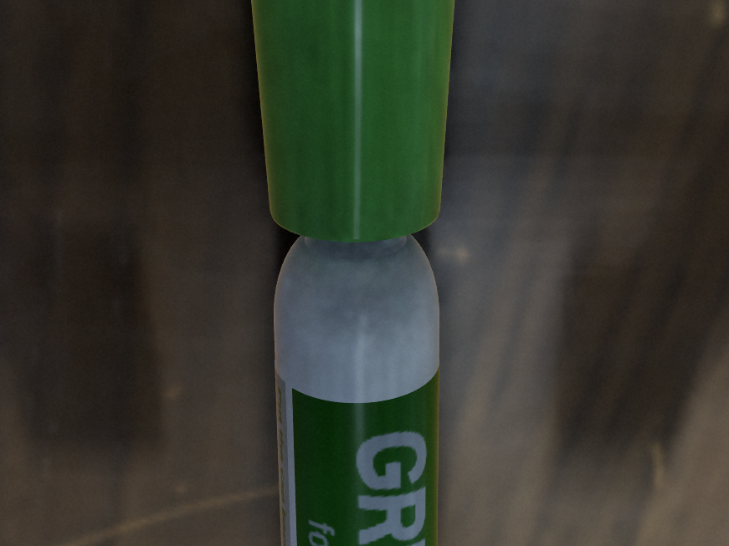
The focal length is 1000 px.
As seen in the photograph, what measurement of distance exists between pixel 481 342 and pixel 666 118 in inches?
1.18

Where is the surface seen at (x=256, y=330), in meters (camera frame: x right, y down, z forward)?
(-0.011, 0.006, 0.106)

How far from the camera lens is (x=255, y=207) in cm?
10.0

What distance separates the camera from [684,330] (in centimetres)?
10.7

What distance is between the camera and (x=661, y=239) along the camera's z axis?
10.3 centimetres

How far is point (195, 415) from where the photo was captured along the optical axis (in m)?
0.111

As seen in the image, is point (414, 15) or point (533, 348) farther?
point (533, 348)

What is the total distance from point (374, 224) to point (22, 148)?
38 mm

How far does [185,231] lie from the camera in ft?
0.333

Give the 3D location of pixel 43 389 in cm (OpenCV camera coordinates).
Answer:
(-3.5, 1.3, 10.9)

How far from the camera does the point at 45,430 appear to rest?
11.1cm

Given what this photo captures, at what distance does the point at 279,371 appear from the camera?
0.095 m

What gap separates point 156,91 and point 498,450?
54mm

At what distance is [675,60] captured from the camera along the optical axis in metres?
0.095

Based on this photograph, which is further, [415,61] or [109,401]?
[109,401]

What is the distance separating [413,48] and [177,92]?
2.8 centimetres

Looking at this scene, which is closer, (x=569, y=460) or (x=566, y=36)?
(x=566, y=36)
